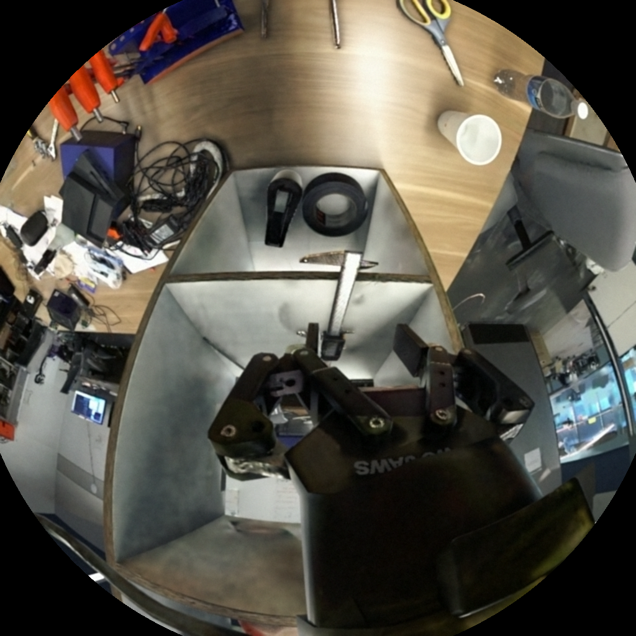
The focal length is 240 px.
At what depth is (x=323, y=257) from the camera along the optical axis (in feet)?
0.646

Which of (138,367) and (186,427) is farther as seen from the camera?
(186,427)

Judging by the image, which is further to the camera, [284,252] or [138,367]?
[284,252]

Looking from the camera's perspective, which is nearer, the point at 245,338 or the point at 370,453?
the point at 370,453

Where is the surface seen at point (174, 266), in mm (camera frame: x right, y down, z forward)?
(-167, -61, 239)

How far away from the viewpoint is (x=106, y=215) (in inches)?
12.45

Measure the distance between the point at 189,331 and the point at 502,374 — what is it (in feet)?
1.061

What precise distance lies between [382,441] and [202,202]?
560 mm

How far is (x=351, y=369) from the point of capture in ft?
1.396

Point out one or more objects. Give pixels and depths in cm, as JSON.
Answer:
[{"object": "digital caliper", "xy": [346, 279], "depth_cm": 21.8}, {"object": "black round tape roll", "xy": [328, 224], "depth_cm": 45.7}, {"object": "white paper cup", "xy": [486, 143], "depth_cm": 25.7}]

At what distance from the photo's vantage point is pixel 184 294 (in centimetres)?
23.9

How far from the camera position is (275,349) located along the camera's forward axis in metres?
0.353

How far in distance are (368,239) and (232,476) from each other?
0.530 metres

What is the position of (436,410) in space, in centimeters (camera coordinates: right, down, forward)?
(4.3, 3.3, 7.4)

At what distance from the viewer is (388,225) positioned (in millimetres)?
369

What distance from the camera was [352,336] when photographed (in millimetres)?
317

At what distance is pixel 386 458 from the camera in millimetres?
65

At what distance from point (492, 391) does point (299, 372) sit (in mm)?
100
